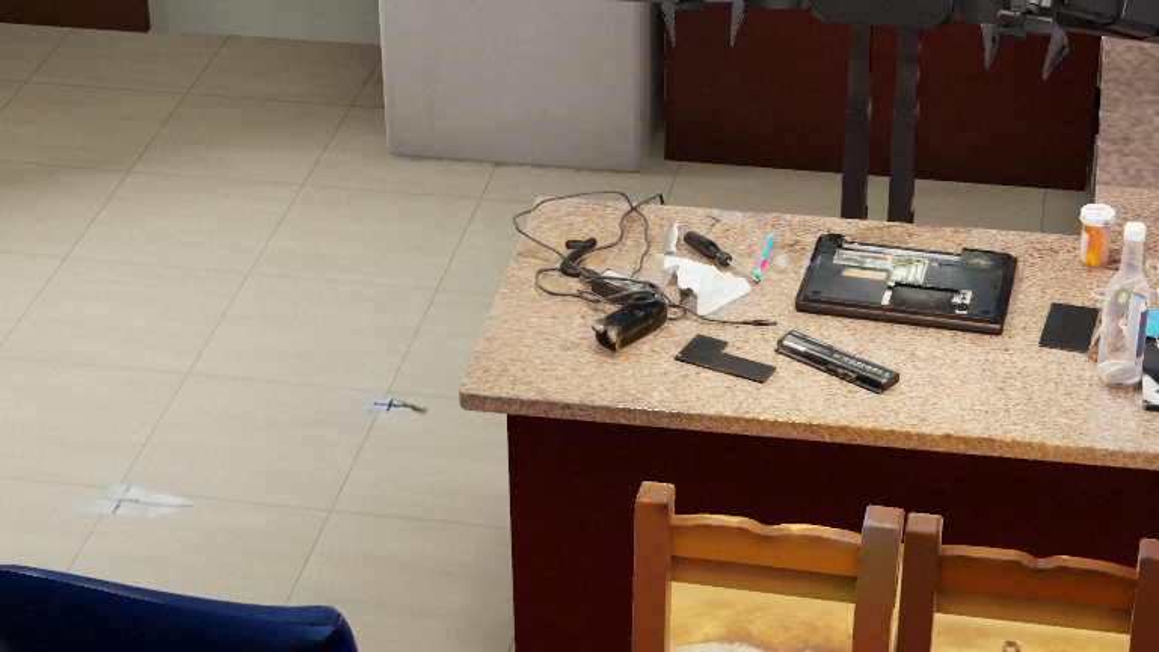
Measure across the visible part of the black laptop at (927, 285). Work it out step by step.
Real span ≈ 34.5 cm
Opposite edges: (806, 271), (1012, 295)
Apparent span = √((1012 − 806)² + (295 − 271)²) = 207 px
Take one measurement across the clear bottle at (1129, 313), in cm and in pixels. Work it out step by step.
Real span ≈ 6.8 cm
Opposite edges: (1103, 311), (1148, 316)
Apparent span = √((1148 − 1103)² + (316 − 311)²) = 45 px
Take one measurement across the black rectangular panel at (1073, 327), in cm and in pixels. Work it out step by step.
Real span ≈ 8.1 cm
Opposite edges: (1044, 323), (1094, 331)
Apparent span = √((1094 − 1044)² + (331 − 323)²) = 51 px
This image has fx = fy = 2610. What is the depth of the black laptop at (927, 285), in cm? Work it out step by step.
Distance = focal length × real span ÷ apparent span = 2610 × 34.5 ÷ 207 = 435.0 cm
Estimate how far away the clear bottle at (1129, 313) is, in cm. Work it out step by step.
Distance = focal length × real span ÷ apparent span = 2610 × 6.8 ÷ 45 = 394.4 cm
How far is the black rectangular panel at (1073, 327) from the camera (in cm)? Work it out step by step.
Distance = focal length × real span ÷ apparent span = 2610 × 8.1 ÷ 51 = 414.5 cm
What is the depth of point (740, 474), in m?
4.382
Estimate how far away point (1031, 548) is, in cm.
434.5
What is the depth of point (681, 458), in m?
4.387
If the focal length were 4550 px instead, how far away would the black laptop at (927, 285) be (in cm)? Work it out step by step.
Distance = focal length × real span ÷ apparent span = 4550 × 34.5 ÷ 207 = 758.3 cm
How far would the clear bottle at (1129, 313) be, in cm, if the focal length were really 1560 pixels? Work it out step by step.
Distance = focal length × real span ÷ apparent span = 1560 × 6.8 ÷ 45 = 235.7 cm
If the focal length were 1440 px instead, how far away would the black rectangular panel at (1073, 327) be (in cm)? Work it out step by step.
Distance = focal length × real span ÷ apparent span = 1440 × 8.1 ÷ 51 = 228.7 cm
